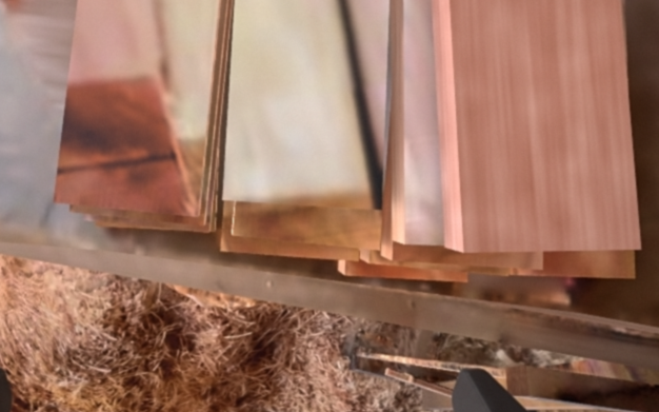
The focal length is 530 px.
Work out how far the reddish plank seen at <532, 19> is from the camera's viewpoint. 23.9 centimeters
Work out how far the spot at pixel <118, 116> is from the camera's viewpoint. 24.5 centimeters
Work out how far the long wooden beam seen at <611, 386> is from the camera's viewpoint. 38.2 centimeters
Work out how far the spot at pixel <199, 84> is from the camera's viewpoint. 25.2 centimeters
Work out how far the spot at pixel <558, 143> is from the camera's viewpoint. 24.3 centimeters
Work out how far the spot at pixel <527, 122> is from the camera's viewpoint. 24.0 centimeters
